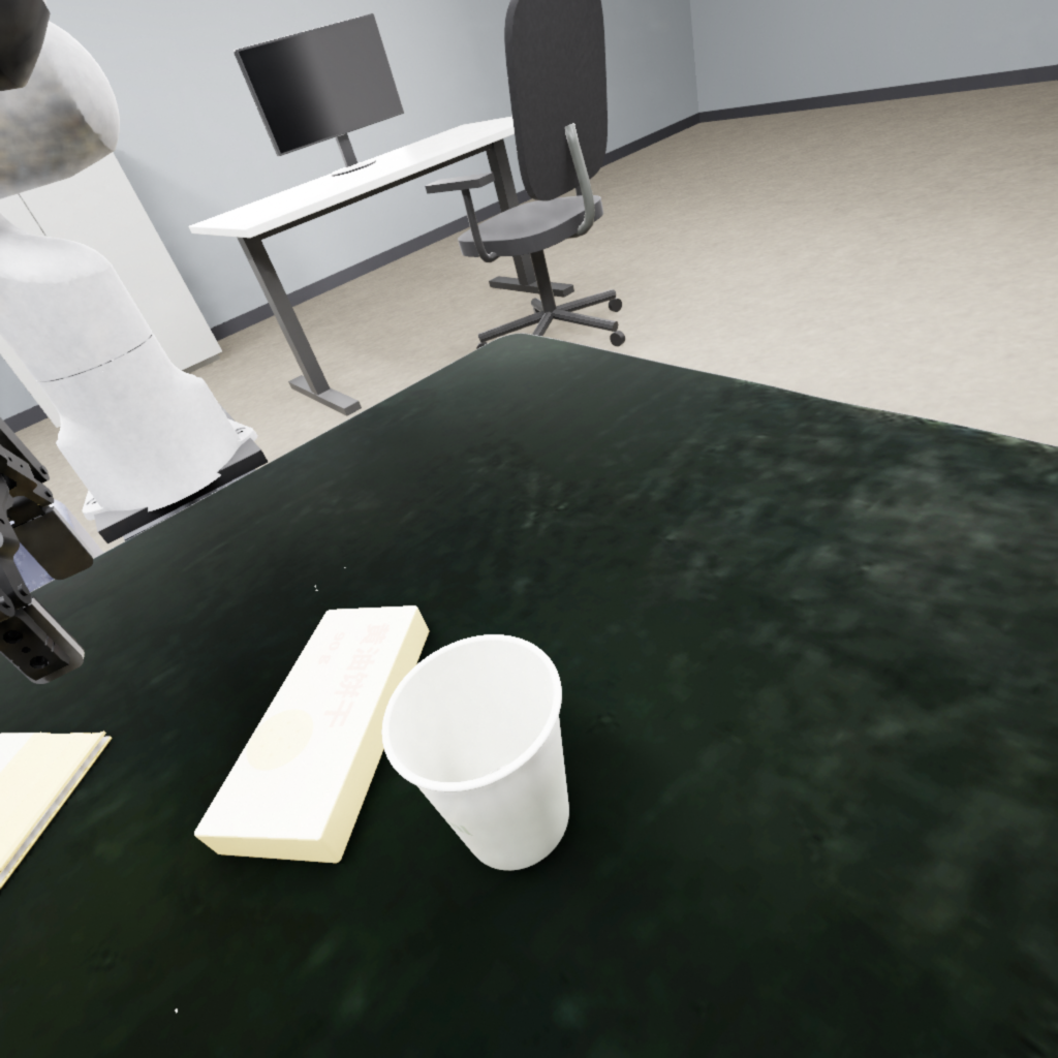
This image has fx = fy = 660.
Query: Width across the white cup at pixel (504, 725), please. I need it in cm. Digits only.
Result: 6.8
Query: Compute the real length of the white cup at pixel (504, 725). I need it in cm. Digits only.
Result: 9.7
